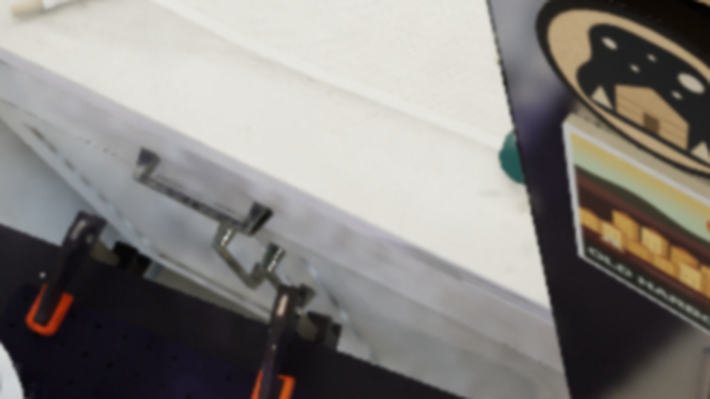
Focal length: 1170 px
the postcard fridge magnet seen at 649,212 distance from lens: 319 mm.
the point at 297,242 distance to camera: 1131 mm.
range offset the point at 201,58 behind the point at 534,301: 134 mm.
